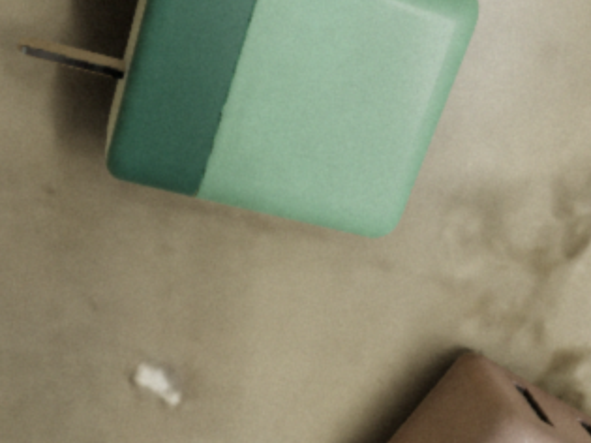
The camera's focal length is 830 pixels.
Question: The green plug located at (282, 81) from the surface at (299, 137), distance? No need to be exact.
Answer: Approx. 1 centimetre

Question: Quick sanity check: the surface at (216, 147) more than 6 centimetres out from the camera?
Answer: Yes

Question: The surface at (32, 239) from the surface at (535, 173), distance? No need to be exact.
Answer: Approx. 9 centimetres

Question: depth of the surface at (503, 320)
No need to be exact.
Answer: Approx. 17 centimetres

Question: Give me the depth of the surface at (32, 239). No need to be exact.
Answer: Approx. 14 centimetres

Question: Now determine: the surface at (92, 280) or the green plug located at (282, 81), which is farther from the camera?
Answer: The surface at (92, 280)

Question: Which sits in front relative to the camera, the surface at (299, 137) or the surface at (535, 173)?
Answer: The surface at (299, 137)

